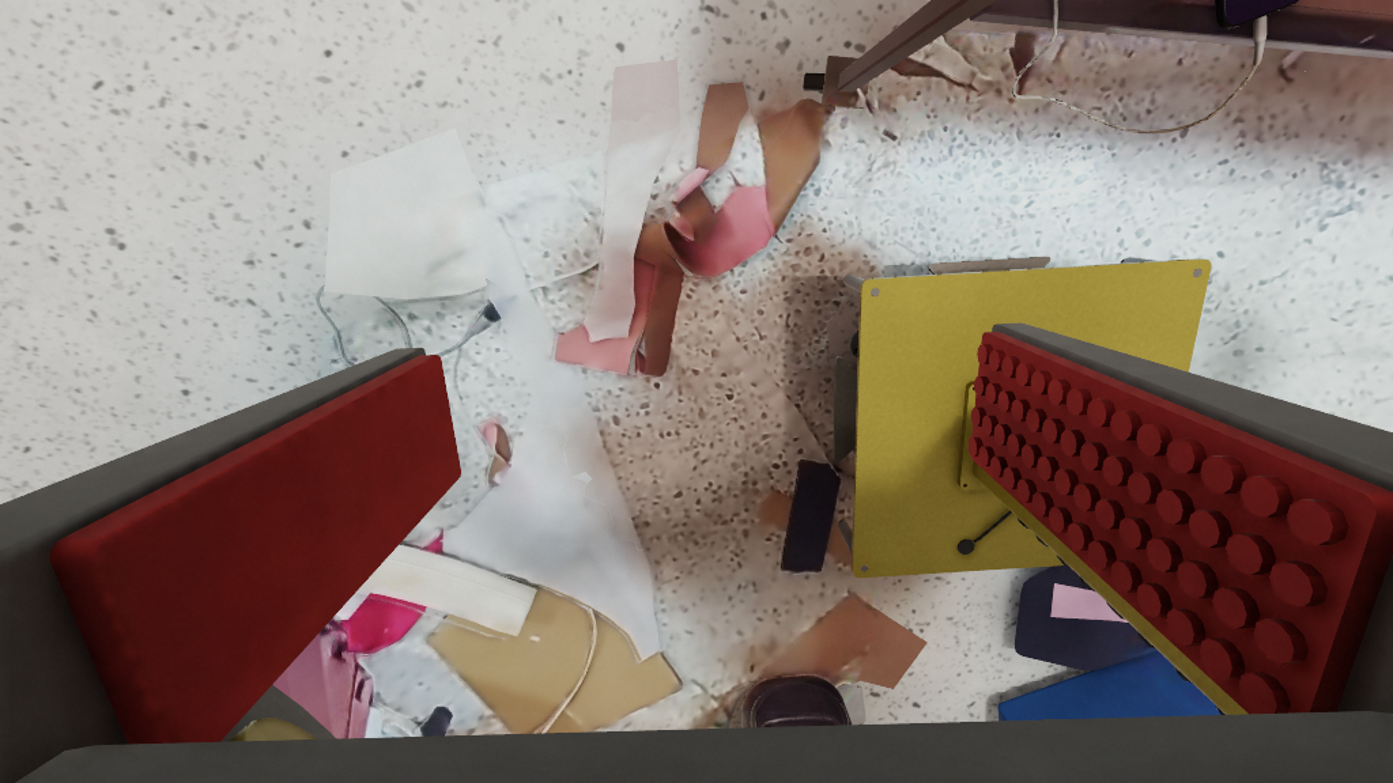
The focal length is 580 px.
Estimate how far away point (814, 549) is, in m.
1.29
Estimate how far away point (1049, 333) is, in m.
0.08
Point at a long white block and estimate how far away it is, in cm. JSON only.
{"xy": [498, 605], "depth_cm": 125.2}
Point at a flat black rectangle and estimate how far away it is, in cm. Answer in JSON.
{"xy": [810, 536], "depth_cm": 127.9}
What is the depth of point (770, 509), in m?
1.26
